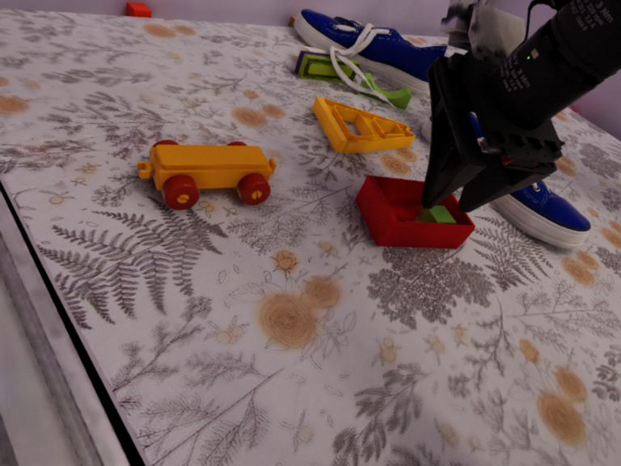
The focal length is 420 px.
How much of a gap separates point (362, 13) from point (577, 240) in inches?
24.78

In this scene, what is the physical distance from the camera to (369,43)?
67.1 centimetres

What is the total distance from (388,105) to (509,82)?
1.107ft

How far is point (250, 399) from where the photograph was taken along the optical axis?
9.76 inches

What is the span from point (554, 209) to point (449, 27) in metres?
0.246

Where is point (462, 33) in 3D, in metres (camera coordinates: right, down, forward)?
(0.135, -0.177, 0.371)

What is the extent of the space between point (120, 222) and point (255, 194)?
108mm

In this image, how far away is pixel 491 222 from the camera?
488mm

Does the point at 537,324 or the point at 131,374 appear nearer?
the point at 131,374

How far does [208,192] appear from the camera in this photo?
1.189 feet

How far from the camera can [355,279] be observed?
34.7 centimetres

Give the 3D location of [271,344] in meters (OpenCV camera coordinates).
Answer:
(-0.026, 0.074, 0.278)

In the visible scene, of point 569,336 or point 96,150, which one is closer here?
point 96,150

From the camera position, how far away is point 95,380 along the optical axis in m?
0.273

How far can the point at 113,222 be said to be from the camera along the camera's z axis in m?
0.306

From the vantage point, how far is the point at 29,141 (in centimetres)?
33.5

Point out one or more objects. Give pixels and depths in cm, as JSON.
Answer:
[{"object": "yellow-green rectangular block", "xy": [314, 69], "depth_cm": 59.2}, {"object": "blue shoe", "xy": [537, 213], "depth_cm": 48.0}, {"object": "yellow toy trestle", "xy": [328, 121], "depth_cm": 49.6}]

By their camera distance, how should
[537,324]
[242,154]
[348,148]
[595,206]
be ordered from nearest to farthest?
[242,154] < [537,324] < [348,148] < [595,206]
